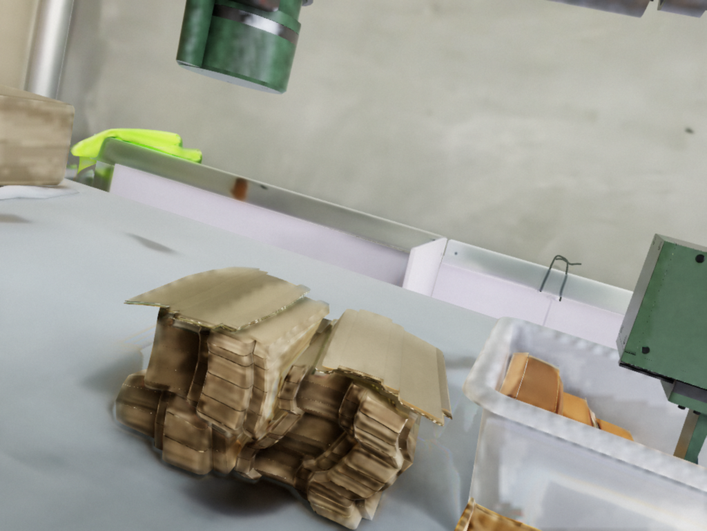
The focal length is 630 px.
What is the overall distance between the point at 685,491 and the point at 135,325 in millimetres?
442

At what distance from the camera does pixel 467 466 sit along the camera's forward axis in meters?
0.455

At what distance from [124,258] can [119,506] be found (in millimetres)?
505

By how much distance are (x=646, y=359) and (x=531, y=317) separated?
1662mm

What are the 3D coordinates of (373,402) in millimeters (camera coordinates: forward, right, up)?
(340, 11, -74)

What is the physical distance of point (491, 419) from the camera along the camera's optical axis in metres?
0.335

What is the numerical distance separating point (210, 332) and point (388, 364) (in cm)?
10.5

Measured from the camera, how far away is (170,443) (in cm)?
35.7

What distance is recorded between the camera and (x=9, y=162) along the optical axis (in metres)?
1.016

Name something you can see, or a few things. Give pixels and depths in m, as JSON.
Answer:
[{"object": "flat tan cardboard sheet", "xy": [264, 296], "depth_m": 0.409}]

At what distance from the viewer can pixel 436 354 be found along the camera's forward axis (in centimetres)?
43.5

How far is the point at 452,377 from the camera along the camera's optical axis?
644 mm

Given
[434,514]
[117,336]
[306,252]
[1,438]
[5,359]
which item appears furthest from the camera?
[306,252]

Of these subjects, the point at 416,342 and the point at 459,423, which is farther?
the point at 459,423

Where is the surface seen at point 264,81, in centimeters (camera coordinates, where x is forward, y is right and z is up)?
(33.4, -4.8, 9.8)

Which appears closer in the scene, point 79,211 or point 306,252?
point 79,211

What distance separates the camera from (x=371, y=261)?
209.8cm

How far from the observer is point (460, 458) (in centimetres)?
46.6
